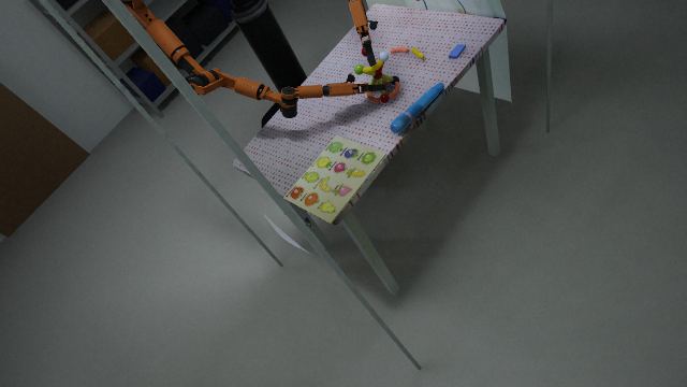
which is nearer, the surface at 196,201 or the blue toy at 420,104 The blue toy at 420,104
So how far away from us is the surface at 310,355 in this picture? 190 centimetres
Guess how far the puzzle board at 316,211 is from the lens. 137 centimetres
